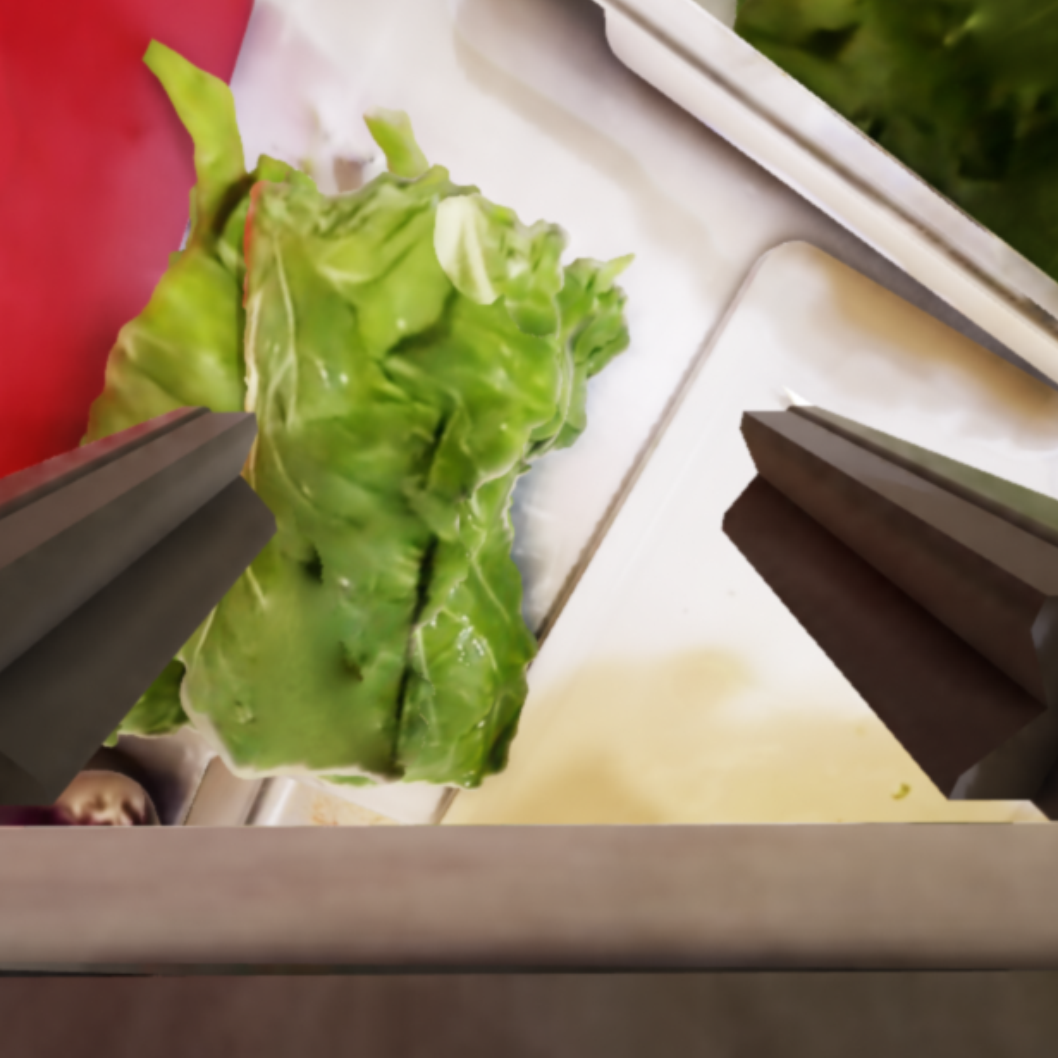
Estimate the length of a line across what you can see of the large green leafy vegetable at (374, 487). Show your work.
Actual span ~ 23.4 cm
Edge pixels: (329, 773), (425, 172)
Span in the image = sqrt((425 - 329)**2 + (773 - 172)**2) = 609 px
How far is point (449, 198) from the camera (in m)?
0.159
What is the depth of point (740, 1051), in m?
0.016
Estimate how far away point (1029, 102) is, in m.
0.160
